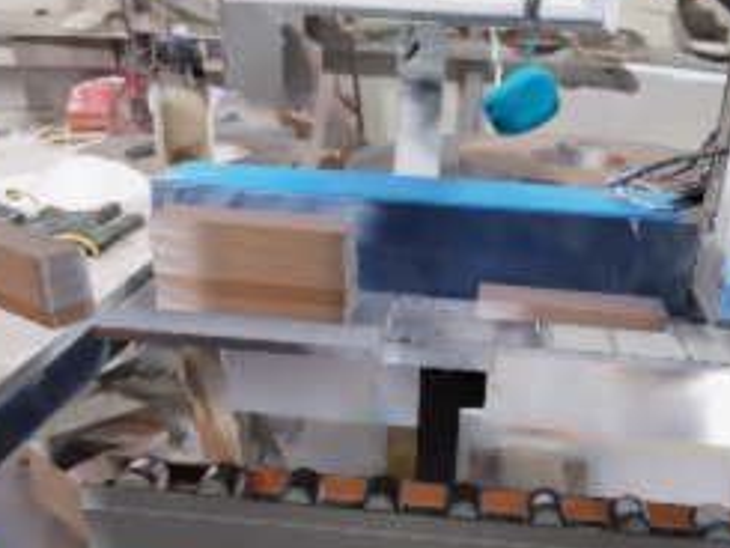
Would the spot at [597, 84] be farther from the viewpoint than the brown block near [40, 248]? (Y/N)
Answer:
Y.
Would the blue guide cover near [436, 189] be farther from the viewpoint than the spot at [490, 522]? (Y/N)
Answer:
Y.
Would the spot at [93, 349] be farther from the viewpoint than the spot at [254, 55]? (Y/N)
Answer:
N.
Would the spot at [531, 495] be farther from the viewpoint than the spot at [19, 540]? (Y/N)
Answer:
N.
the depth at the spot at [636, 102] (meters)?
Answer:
2.570
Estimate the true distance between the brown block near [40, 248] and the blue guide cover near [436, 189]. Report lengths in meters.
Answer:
0.377
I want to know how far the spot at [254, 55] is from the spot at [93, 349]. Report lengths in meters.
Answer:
1.624
